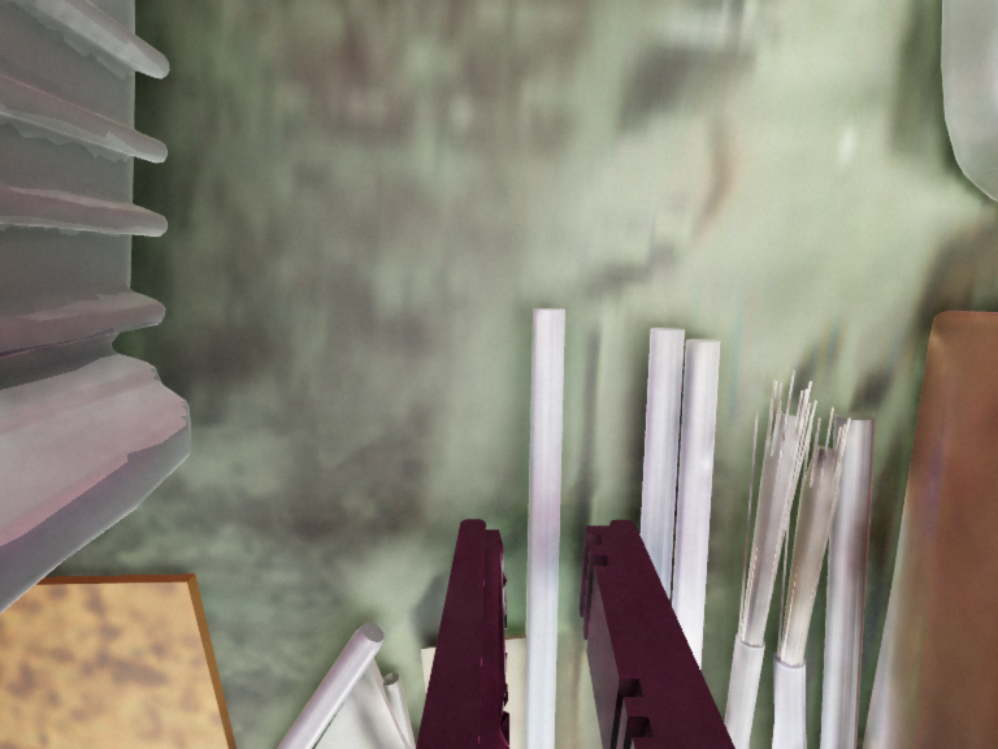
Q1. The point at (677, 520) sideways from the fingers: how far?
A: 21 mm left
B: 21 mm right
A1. B

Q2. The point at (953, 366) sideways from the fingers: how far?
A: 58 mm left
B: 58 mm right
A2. B

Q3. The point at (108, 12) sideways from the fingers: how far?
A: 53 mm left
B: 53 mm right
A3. A

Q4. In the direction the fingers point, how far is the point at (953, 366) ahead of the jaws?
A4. 8 mm

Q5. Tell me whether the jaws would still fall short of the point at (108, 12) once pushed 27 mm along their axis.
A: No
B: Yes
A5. A

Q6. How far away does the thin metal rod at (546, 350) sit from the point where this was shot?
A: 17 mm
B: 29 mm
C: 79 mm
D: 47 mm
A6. C

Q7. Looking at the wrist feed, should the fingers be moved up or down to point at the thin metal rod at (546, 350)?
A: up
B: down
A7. A

